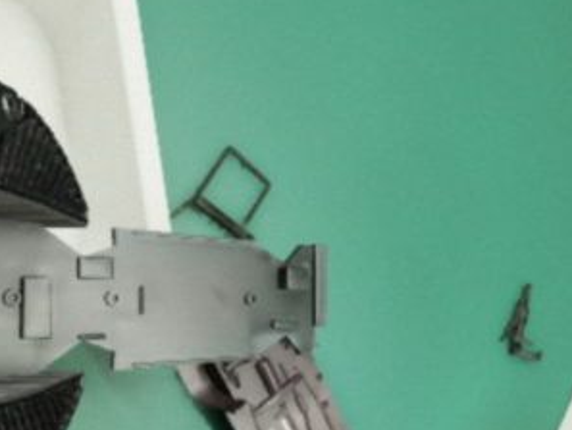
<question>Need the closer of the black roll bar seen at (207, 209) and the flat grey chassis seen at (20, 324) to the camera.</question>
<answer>Going with the flat grey chassis.</answer>
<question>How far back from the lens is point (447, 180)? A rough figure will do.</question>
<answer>It's about 49 centimetres away.</answer>
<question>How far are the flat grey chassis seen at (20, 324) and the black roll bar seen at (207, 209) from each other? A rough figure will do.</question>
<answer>About 19 centimetres apart.</answer>
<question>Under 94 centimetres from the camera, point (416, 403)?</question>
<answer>yep</answer>
